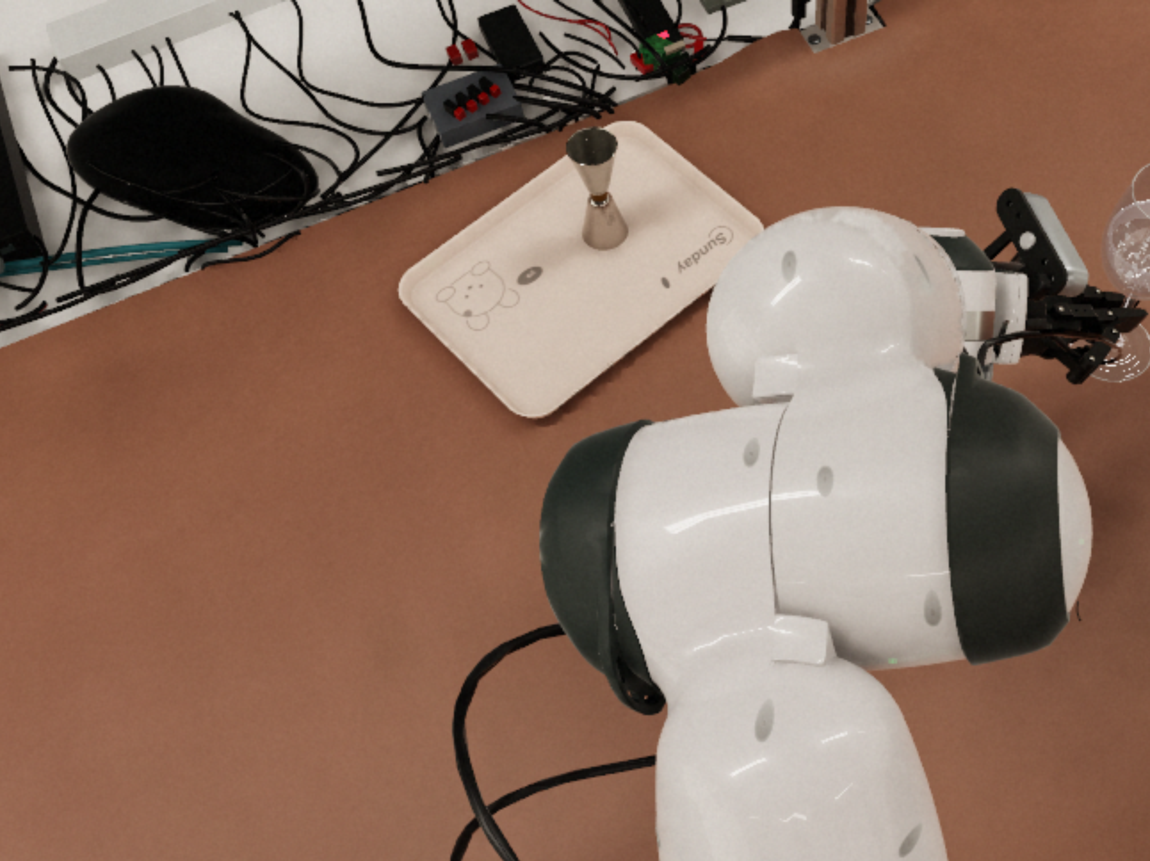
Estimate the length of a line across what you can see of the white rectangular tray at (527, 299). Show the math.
Real size: about 30.2 cm
Edge pixels: (459, 357), (697, 171)
Size in pixels = sqrt((697 - 459)^2 + (357 - 171)^2) = 302 px
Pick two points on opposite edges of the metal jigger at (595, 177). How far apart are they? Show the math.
Real size: about 12.4 cm
Edge pixels: (589, 126), (604, 250)
Size in pixels = sqrt((604 - 589)^2 + (250 - 126)^2) = 125 px
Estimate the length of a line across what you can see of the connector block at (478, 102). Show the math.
Real size: about 9.0 cm
Edge pixels: (432, 120), (514, 90)
Size in pixels = sqrt((514 - 432)^2 + (120 - 90)^2) = 87 px
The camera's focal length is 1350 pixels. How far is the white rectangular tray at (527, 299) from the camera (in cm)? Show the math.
Distance = focal length * real size / size in pixels = 1350 * 30.2 / 302 = 135.0 cm
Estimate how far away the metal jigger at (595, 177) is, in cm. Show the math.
Distance = focal length * real size / size in pixels = 1350 * 12.4 / 125 = 133.9 cm
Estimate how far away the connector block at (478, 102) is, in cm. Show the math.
Distance = focal length * real size / size in pixels = 1350 * 9.0 / 87 = 139.7 cm
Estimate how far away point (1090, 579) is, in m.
1.118
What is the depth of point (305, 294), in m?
1.306
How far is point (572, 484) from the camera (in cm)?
53.2
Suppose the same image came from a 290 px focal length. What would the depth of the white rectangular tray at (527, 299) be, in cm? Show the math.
Distance = focal length * real size / size in pixels = 290 * 30.2 / 302 = 29.0 cm
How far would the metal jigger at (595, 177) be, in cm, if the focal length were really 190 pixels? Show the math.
Distance = focal length * real size / size in pixels = 190 * 12.4 / 125 = 18.8 cm
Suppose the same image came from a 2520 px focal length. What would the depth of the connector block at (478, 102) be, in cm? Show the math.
Distance = focal length * real size / size in pixels = 2520 * 9.0 / 87 = 260.7 cm
